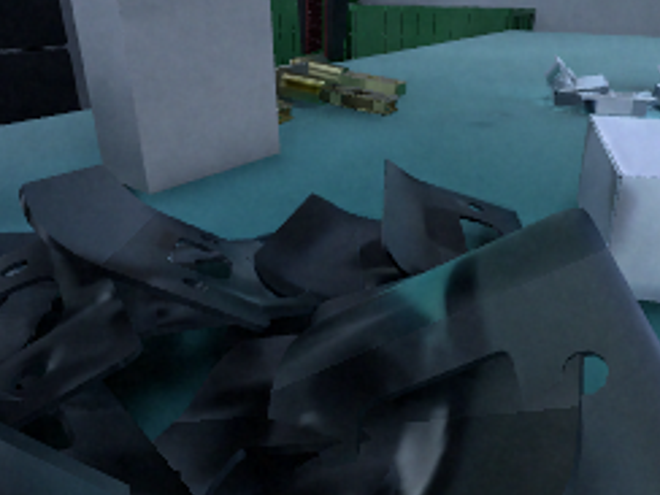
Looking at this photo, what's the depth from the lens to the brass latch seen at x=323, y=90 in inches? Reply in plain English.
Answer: Approximately 13.5 in.
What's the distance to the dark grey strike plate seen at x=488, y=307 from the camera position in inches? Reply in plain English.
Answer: 2.9 in or so.
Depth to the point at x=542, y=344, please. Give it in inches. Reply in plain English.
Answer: The camera is 2.5 in from the point at x=542, y=344.
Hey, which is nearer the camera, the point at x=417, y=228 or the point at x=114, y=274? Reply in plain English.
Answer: It looks like the point at x=114, y=274 is nearer.
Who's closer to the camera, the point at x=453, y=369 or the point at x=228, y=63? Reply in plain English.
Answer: It's the point at x=453, y=369.
